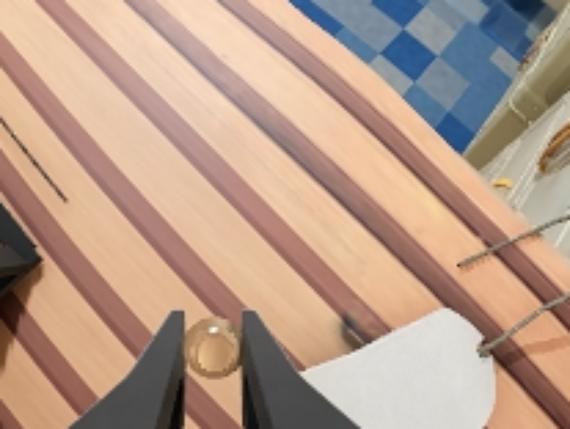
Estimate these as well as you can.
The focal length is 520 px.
1. Compare the depth of point (499,248) and point (417,342); which is closer to the camera?
1. point (499,248)
2. point (417,342)
2. point (417,342)
2. What is the distance between the camera and point (546,166)?
1. 59 inches
2. 20 inches
3. 35 inches
2. 20 inches
3. Based on this photo, what's the distance between point (433,380) and point (499,248)?
1. 4 inches
2. 6 inches
3. 11 inches
1. 4 inches
4. How far away does point (433,380) sit from the point where this was shot?
1. 8 inches
2. 4 inches
1. 8 inches
5. What's the distance between point (546,166) and point (417,342)?
1. 15 inches
2. 22 inches
1. 15 inches
